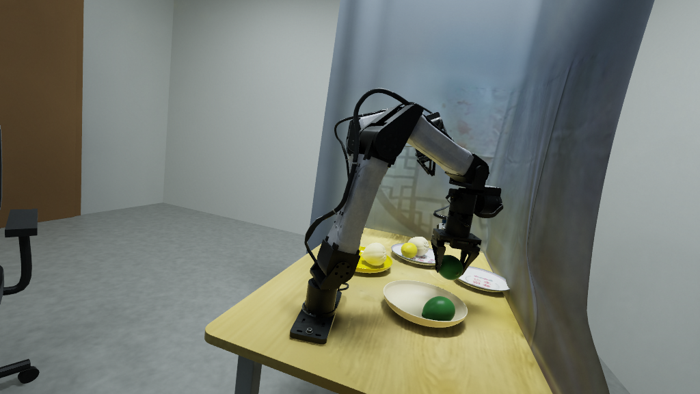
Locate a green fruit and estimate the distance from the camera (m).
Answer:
(447,271), 0.744 m

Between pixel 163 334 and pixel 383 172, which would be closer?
pixel 383 172

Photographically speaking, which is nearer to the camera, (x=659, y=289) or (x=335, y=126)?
(x=335, y=126)

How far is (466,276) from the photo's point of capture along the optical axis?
39.39 inches

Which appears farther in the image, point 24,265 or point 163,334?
point 163,334

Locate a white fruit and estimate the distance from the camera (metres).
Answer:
(372, 256), 0.943 metres

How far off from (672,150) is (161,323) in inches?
117.74

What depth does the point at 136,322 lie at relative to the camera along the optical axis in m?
1.684

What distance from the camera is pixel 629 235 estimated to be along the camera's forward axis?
1.960 meters

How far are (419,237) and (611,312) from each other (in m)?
1.775

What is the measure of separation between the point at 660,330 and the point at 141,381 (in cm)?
248.3

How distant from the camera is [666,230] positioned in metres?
1.669

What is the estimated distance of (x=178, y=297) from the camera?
6.530ft

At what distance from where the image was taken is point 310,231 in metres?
0.668

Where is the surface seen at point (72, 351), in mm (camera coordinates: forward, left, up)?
(1417, 1265, -707)

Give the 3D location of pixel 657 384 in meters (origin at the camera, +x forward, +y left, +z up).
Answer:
(1.536, -1.524, -0.929)

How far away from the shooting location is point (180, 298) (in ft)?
6.490

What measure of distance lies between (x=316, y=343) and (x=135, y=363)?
4.389 ft

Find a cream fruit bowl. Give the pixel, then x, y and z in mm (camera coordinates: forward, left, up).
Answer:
[404,295], at (787, -138, -251)

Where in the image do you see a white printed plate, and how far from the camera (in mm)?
[481,278], 1002 mm

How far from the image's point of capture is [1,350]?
1.365 metres
